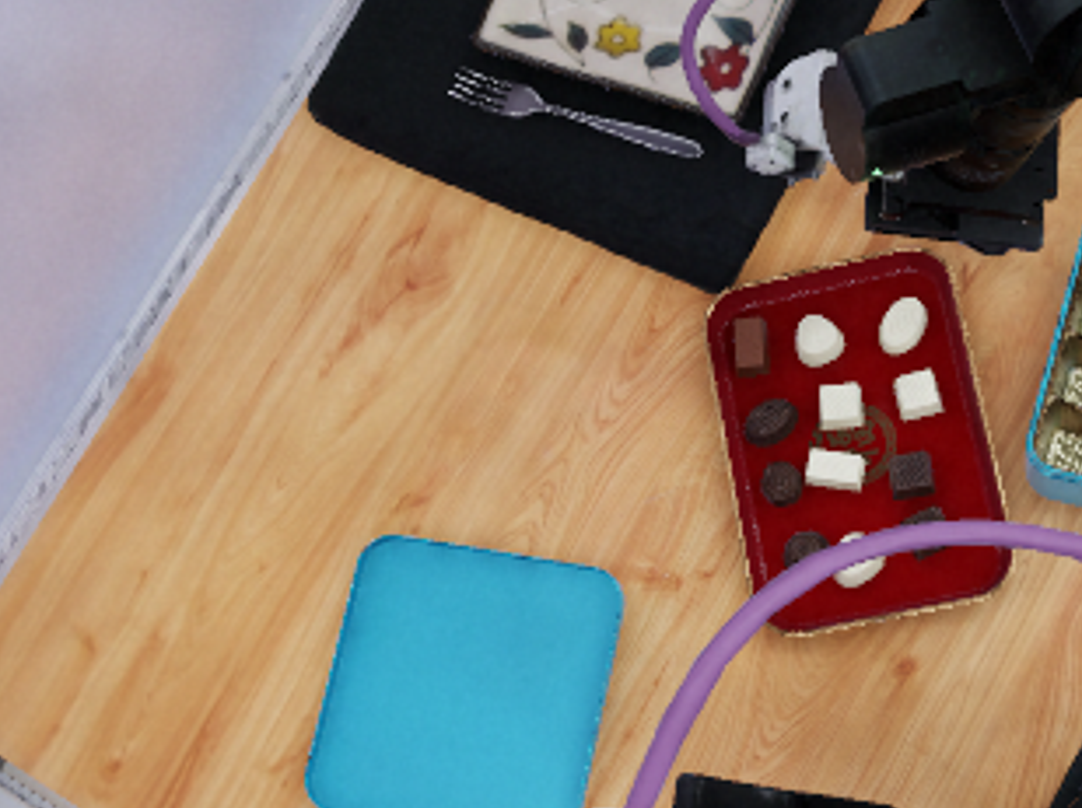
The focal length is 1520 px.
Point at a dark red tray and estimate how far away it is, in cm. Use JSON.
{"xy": [947, 431], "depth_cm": 97.4}
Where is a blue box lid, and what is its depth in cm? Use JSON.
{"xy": [449, 704], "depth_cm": 99.1}
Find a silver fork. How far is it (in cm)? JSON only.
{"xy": [688, 148], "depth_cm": 105.1}
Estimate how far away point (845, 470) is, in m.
0.96
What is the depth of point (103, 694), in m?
1.04
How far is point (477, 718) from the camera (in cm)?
98.5
